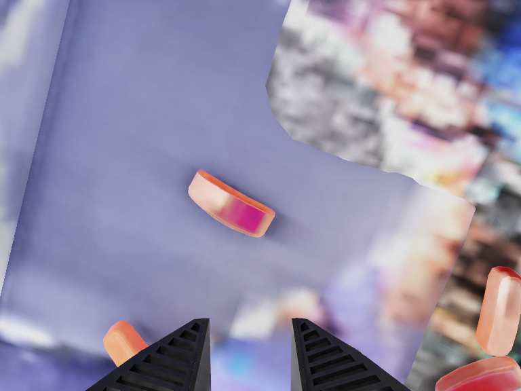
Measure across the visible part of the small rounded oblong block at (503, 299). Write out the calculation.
Real size ~ 3.4 cm
Edges: (491, 354), (510, 268)
Size in pixels = sqrt((510 - 491)**2 + (354 - 268)**2) = 88 px
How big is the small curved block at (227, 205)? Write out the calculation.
Real size ~ 3.3 cm
Edges: (190, 184), (267, 228)
Size in pixels = sqrt((267 - 190)**2 + (228 - 184)**2) = 89 px
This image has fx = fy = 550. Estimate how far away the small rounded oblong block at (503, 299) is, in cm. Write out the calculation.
Depth = focal length * real size / size in pixels = 550 * 3.4 / 88 = 21.2 cm
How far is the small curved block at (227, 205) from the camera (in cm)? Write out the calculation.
Depth = focal length * real size / size in pixels = 550 * 3.3 / 89 = 20.4 cm
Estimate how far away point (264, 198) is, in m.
0.218
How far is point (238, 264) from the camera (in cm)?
22.4
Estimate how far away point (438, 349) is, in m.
0.226
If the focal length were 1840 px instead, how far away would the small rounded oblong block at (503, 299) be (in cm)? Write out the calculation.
Depth = focal length * real size / size in pixels = 1840 * 3.4 / 88 = 71.1 cm
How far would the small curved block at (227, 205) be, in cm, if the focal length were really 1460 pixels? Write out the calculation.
Depth = focal length * real size / size in pixels = 1460 * 3.3 / 89 = 54.1 cm
